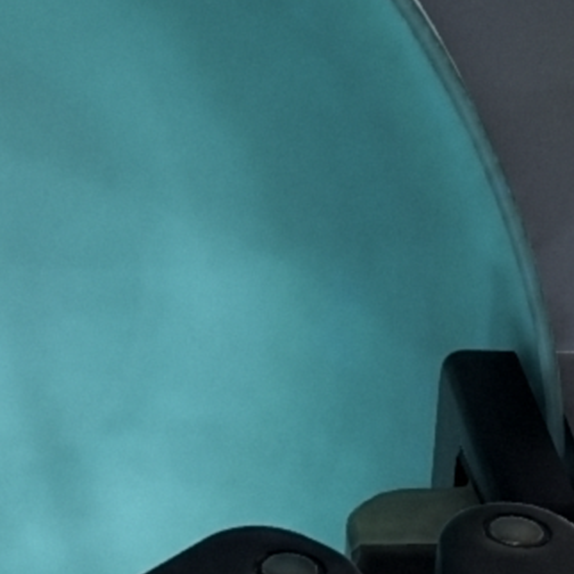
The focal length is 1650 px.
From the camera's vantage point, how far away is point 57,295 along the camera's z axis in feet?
0.729

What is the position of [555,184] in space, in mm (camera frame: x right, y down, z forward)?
(35, -13, 217)

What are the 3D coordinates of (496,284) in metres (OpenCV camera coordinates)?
(0.022, 0.000, 0.175)

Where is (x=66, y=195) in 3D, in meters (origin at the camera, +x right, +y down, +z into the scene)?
(-0.029, -0.012, 0.218)

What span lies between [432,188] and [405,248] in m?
0.012

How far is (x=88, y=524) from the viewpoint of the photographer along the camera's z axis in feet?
0.757

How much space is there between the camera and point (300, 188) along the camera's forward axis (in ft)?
0.673

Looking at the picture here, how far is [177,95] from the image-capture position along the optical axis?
0.208 metres

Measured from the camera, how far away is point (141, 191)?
0.216 meters

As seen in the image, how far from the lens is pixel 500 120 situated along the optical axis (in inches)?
8.48

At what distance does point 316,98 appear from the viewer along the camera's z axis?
19.7cm

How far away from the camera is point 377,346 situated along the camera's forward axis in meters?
0.206

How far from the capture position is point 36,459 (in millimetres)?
231
